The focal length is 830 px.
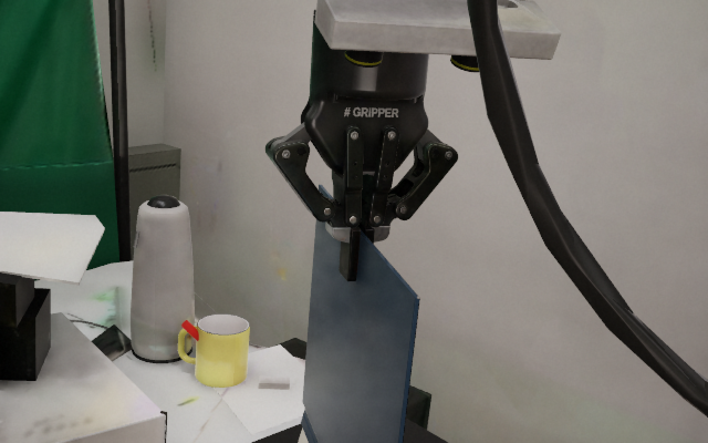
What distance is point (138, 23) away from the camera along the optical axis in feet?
7.54

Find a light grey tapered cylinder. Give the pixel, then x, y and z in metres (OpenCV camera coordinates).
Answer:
(168, 246), at (-0.290, 0.039, 1.293)

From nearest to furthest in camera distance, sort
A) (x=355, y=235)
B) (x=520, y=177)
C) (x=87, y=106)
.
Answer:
(x=520, y=177) → (x=355, y=235) → (x=87, y=106)

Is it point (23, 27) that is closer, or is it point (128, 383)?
point (128, 383)

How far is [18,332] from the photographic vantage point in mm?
1012

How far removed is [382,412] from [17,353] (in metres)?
0.68

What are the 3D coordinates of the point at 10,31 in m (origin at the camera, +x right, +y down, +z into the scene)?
(-0.613, -0.338, 1.473)

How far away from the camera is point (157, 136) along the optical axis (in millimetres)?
2445

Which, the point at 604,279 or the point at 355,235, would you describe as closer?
the point at 604,279

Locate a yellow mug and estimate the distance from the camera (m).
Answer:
(219,362), 1.267 m

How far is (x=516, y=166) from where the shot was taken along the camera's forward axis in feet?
0.67

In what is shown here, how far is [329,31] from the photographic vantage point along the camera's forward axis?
1.384ft

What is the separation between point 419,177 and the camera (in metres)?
0.56

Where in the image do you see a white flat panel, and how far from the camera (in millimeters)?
[64,250], 1085 millimeters

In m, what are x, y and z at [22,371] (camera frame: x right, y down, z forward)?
(-0.412, 0.186, 1.027)

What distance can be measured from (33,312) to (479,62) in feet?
3.10

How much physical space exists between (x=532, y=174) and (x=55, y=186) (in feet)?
5.10

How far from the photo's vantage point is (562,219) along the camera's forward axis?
0.681 ft

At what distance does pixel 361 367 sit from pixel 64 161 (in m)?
1.24

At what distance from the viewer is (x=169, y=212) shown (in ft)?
4.22
